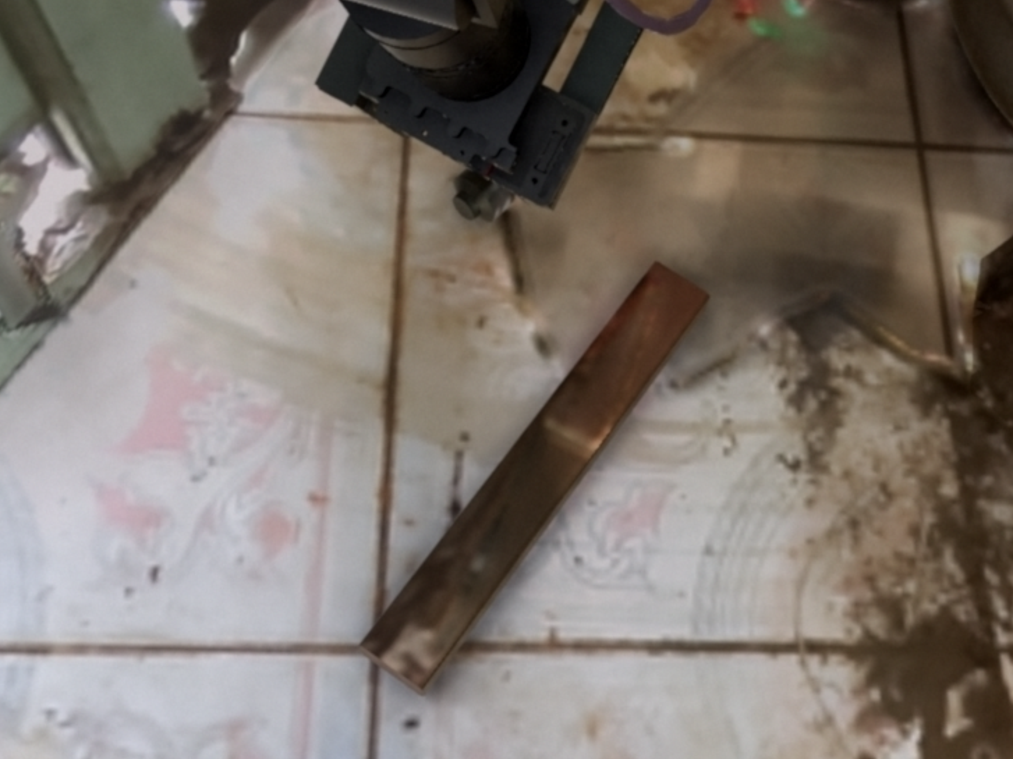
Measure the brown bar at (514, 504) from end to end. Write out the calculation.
Real size ≈ 25.1 cm
Opposite edges: (388, 673), (685, 278)
Apparent size = sqrt((685 - 388)^2 + (673 - 278)^2) = 494 px
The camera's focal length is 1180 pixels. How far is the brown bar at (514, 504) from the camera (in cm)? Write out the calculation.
Distance = focal length * real size / apparent size = 1180 * 25.1 / 494 = 60.0 cm
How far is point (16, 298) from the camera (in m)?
0.56
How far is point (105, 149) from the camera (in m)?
0.57
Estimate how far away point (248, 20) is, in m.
0.64
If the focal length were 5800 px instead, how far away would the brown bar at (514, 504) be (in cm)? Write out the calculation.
Distance = focal length * real size / apparent size = 5800 * 25.1 / 494 = 294.7 cm
